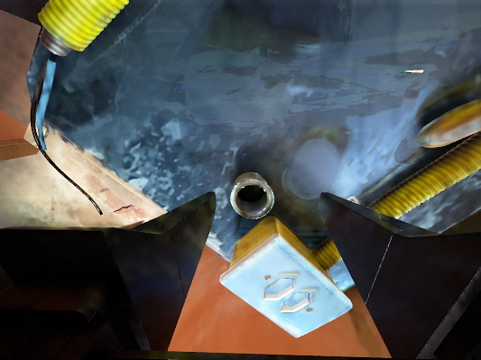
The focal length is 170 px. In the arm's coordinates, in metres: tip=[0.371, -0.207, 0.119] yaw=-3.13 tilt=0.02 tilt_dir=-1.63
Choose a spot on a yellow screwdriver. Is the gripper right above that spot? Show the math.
Yellow screwdriver: pixel (448, 122)
Spot straight below the gripper: (262, 168)
Offset right in the image ≈ 0.144 m
Offset up in the image ≈ 0.045 m
Image right, in the arm's axes = (cos(yaw), sin(yaw)) = (cos(-3.13), sin(-3.13)) = (-1.000, -0.012)
Image up, in the arm's axes = (-sin(yaw), cos(yaw)) = (0.012, -1.000)
Move = offset right × image right + offset up × image up = 0.144 × (-1.000, -0.012) + 0.045 × (0.012, -1.000) = (-0.143, -0.047) m
Target = tip + move = (0.371, -0.207) + (-0.143, -0.047) = (0.228, -0.254) m
Distance to move = √((-0.143)² + (-0.047)²) = 0.151 m
Lined up (within 0.02 m)? 0.151 ≥ 0.02, so no
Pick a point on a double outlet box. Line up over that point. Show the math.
Double outlet box: pixel (300, 289)
Spot straight below the gripper: (262, 168)
Offset right in the image ≈ 0.035 m
Offset up in the image ≈ -0.099 m
Image right, in the arm's axes = (cos(yaw), sin(yaw)) = (cos(-3.13), sin(-3.13)) = (-1.000, -0.012)
Image up, in the arm's axes = (-sin(yaw), cos(yaw)) = (0.012, -1.000)
Move = offset right × image right + offset up × image up = 0.035 × (-1.000, -0.012) + (-0.099) × (0.012, -1.000) = (-0.036, 0.099) m
Target = tip + move = (0.371, -0.207) + (-0.036, 0.099) = (0.335, -0.108) m
Distance to move = √((-0.036)² + 0.099²) = 0.105 m
Lined up before the move (within 0.02 m)? 0.105 ≥ 0.02, so no
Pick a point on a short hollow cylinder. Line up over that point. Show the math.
Short hollow cylinder: pixel (245, 209)
Spot straight below the gripper: (262, 168)
Offset right in the image ≈ -0.017 m
Offset up in the image ≈ -0.038 m
Image right, in the arm's axes = (cos(yaw), sin(yaw)) = (cos(-3.13), sin(-3.13)) = (-1.000, -0.012)
Image up, in the arm's axes = (-sin(yaw), cos(yaw)) = (0.012, -1.000)
Move = offset right × image right + offset up × image up = -0.017 × (-1.000, -0.012) + (-0.038) × (0.012, -1.000) = (0.017, 0.038) m
Target = tip + move = (0.371, -0.207) + (0.017, 0.038) = (0.388, -0.169) m
Distance to move = √(0.017² + 0.038²) = 0.042 m
Lined up before the move (within 0.02 m)? 0.042 ≥ 0.02, so no
